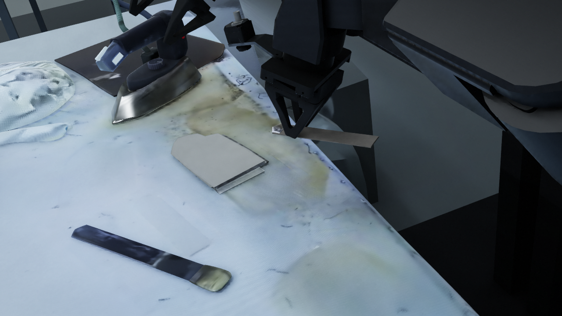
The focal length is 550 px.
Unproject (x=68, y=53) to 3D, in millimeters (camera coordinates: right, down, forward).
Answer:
(-478, -234, 1226)

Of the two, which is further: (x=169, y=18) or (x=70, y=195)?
(x=169, y=18)

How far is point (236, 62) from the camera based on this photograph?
1.014 m

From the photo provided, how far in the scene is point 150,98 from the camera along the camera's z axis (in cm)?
87.9

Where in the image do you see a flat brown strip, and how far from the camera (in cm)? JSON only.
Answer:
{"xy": [331, 136], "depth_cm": 64.1}

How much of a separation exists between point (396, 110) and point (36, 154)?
1.736 m

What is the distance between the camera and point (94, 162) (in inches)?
30.29

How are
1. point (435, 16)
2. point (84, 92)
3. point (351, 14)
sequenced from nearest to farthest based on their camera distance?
point (435, 16), point (351, 14), point (84, 92)

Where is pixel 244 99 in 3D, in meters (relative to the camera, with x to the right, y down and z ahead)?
(-0.058, -0.093, 0.868)

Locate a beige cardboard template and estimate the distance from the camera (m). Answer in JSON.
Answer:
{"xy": [202, 160], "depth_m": 0.715}

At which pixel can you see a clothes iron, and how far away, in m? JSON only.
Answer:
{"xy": [138, 98], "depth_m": 0.870}

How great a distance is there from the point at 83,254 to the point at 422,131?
1744 millimetres

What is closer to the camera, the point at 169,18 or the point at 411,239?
the point at 169,18

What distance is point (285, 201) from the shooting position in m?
0.618

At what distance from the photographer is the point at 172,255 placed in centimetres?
56.4

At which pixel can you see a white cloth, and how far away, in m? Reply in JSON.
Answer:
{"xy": [38, 135], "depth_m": 0.850}

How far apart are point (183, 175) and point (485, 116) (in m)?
0.418

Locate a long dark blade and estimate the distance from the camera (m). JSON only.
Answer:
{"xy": [211, 278], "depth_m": 0.522}

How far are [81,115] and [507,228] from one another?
78.6cm

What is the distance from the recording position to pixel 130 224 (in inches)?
24.72

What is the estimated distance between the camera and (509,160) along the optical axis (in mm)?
938

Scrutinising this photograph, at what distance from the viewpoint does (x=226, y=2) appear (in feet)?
8.077
